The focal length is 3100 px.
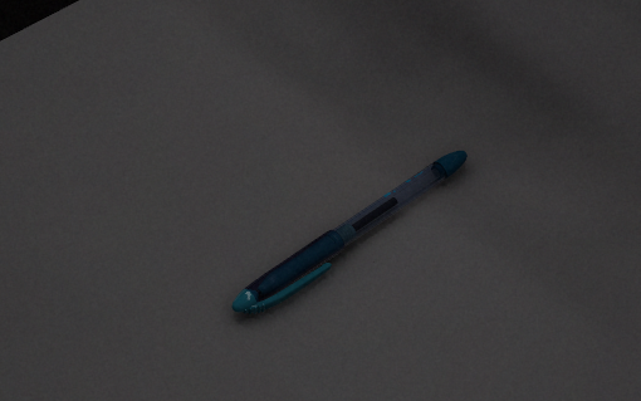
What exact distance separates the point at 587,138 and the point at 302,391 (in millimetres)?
219

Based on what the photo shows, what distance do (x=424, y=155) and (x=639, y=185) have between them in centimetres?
11.1

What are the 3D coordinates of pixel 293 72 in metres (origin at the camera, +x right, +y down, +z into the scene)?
(-0.014, -0.067, 1.623)

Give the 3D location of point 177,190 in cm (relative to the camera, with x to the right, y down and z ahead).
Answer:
(-7.2, -0.5, 156.2)

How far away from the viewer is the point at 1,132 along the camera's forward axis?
5.276 ft

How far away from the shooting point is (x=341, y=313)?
1484mm

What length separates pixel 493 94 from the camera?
1.595 m

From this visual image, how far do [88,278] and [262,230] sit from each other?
0.089 meters

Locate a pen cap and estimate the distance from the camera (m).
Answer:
(269, 285), 1.487 m

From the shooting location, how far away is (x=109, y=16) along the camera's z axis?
1.672 meters

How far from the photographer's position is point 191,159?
1.579m

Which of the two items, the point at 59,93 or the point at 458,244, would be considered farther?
the point at 59,93

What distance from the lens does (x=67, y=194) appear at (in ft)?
5.142

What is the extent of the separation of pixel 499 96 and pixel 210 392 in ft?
0.810

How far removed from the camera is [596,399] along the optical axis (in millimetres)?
1427

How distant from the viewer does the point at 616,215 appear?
1518 mm
